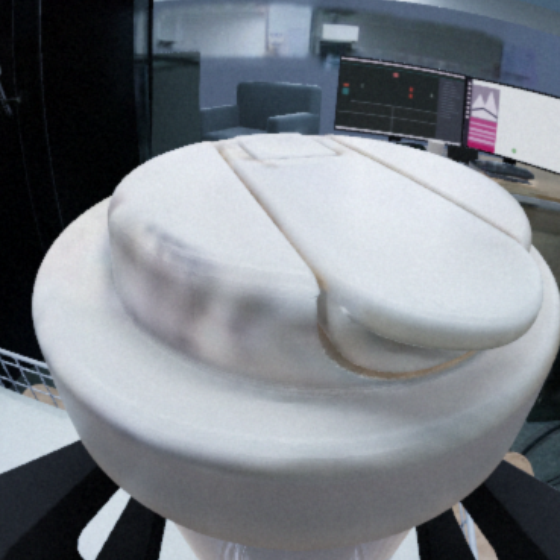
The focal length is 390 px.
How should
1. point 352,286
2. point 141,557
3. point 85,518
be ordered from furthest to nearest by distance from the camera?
point 141,557
point 85,518
point 352,286

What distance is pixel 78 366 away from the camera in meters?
0.033

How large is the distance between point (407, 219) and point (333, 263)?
1.2 centimetres

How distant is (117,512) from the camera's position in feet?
0.706

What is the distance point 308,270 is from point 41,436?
0.330 meters

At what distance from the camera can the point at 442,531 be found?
0.078 metres

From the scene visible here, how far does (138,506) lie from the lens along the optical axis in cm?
8.6

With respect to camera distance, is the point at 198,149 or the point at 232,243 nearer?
the point at 232,243

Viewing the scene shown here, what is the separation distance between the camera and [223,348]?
0.101ft

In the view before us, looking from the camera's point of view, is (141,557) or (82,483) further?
(141,557)

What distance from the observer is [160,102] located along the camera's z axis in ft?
5.200

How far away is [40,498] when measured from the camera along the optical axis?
4.8cm

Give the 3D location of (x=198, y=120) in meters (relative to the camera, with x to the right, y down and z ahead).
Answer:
(-0.396, -0.738, 1.685)

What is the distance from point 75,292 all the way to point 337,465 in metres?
0.035

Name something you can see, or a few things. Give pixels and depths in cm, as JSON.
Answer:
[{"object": "lidded bottle", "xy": [368, 339], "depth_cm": 2.8}]

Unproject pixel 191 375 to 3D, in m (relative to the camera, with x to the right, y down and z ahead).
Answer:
(-0.008, 0.008, 0.032)

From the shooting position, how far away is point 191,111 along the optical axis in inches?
65.08

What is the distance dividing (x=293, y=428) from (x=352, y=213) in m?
0.021
